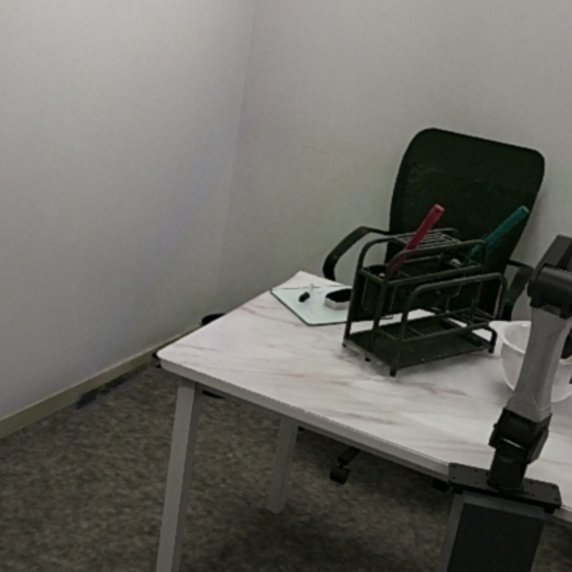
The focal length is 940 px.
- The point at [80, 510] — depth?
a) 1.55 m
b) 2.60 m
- b)
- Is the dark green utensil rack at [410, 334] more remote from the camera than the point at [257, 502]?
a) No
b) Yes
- a)
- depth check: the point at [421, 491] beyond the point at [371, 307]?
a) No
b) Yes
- b)
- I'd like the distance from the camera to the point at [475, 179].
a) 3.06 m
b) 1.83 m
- a)
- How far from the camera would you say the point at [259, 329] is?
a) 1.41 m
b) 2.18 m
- b)
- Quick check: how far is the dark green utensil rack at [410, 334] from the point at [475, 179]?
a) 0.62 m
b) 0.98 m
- b)
